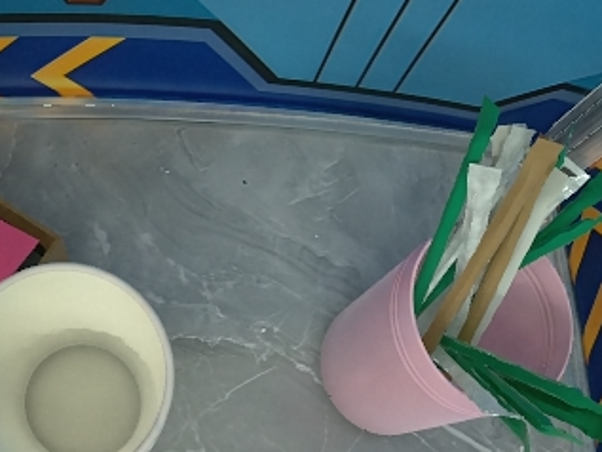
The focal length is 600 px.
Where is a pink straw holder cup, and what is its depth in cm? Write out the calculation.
Position in the image: (361, 357)
Endpoints: (370, 286), (415, 430)
Size in pixels = √((415 - 370)² + (430 - 286)²) = 151 px
Actual size ≈ 9.5 cm
Depth = focal length · actual size / size in pixels = 600 · 9.5 / 151 = 37.7 cm
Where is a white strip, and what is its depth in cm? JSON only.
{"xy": [477, 177], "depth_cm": 26.0}
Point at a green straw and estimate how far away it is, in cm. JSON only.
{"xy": [428, 274], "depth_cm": 31.2}
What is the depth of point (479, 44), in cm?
43.6
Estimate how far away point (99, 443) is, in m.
0.31
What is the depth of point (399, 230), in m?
0.48
